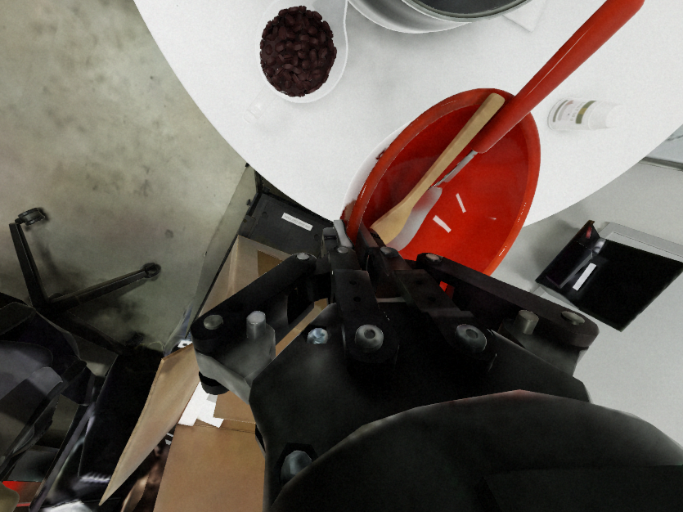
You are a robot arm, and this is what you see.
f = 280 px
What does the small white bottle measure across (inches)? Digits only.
1.6
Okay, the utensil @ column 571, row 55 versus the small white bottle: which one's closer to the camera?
utensil
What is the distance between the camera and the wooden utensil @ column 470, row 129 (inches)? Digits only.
6.1
